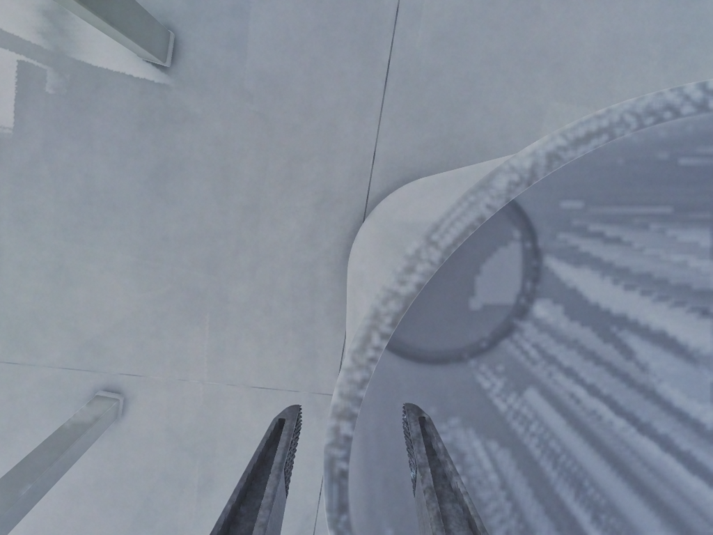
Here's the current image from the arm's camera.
| the spot at pixel column 9, row 447 camera distance | 360 millimetres |
| Distance (the spot at pixel column 707, row 380, the spot at pixel column 622, row 505) | 85 millimetres |
| the spot at pixel column 257, row 502 → the spot at pixel column 9, row 447 length | 434 millimetres |
| the spot at pixel column 257, row 502 range from camera | 97 millimetres |
| sensor-to-spot at pixel column 151, row 466 distance | 377 millimetres |
| the spot at pixel column 604, row 195 camera range | 218 millimetres |
| camera-to-spot at pixel column 287, row 357 distance | 358 millimetres |
| the spot at pixel column 707, row 380 camera distance | 198 millimetres |
